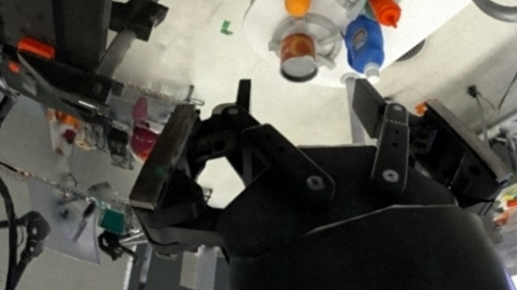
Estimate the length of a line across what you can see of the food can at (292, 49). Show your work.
True size ~ 6.1 cm
Opposite edges: (280, 50), (316, 48)
Apparent size = sqrt((316 - 280)**2 + (50 - 48)**2) = 36 px
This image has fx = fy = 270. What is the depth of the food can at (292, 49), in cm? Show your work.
Distance from the camera = focal length * true size / apparent size = 270 * 6.1 / 36 = 45.8 cm
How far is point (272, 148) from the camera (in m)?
0.092
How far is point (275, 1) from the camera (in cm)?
42.9
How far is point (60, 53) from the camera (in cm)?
19.8
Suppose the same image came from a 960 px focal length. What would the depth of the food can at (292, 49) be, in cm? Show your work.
Distance from the camera = focal length * true size / apparent size = 960 * 6.1 / 36 = 162.7 cm
